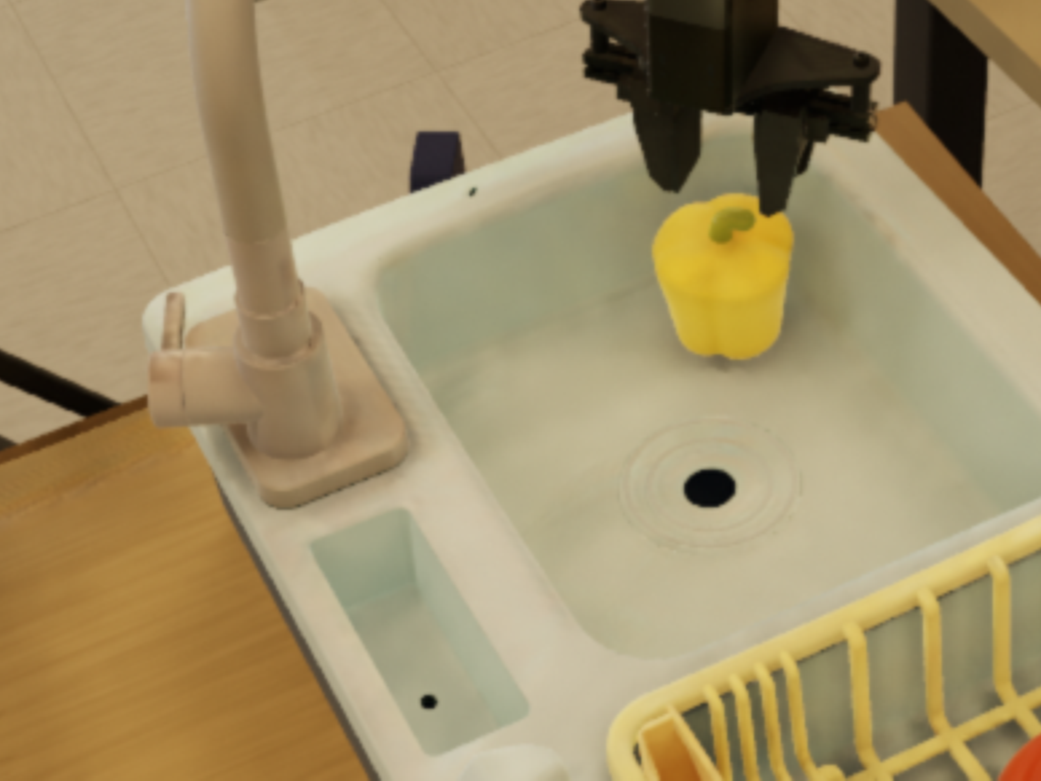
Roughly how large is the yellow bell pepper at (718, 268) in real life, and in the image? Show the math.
Physical span ≈ 5.7 cm
Opposite edges: (706, 354), (730, 193)
Span in pixels = √((730 - 706)² + (354 - 193)²) = 163 px
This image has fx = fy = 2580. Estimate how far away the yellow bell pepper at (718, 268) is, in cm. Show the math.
Depth = focal length × physical span / span in pixels = 2580 × 5.7 / 163 = 90.2 cm
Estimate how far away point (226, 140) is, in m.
0.729
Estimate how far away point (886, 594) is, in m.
0.754
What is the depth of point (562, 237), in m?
0.922
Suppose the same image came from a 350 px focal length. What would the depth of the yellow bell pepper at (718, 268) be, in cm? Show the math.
Depth = focal length × physical span / span in pixels = 350 × 5.7 / 163 = 12.2 cm
